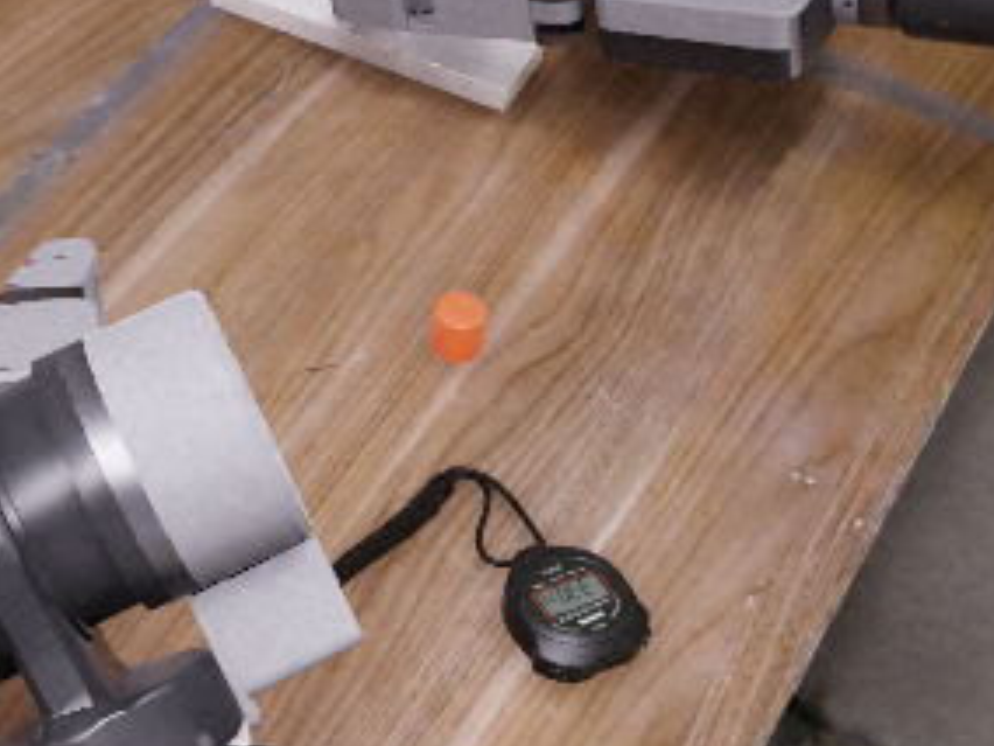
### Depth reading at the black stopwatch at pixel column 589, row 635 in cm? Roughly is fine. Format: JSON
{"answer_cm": 93}

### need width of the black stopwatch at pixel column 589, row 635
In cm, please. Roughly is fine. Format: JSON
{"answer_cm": 6}

